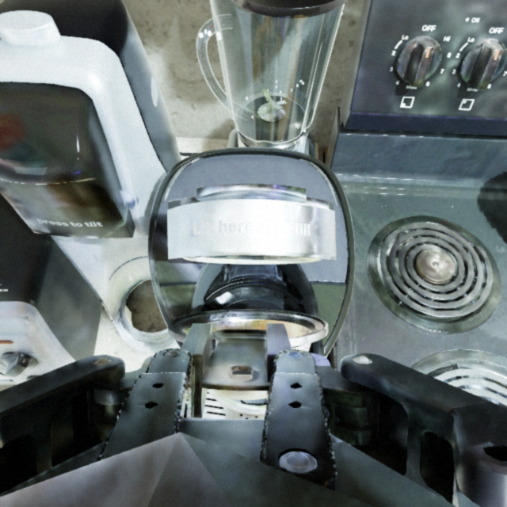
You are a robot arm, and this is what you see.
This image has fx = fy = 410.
[request] Along the gripper's axis, how far is the blender jar at (280, 115) ahead of the jaws?
A) 73.5 cm B) 35.2 cm
[reply] B
[request] From the hand camera, give the blender jar at (280, 115)'s vertical offset from the gripper centerline.
A) 17.0 cm down B) 17.0 cm up
[reply] B
[request] Is the blender jar at (280, 115) leftwards compared to the claw?
A) No B) Yes
[reply] A
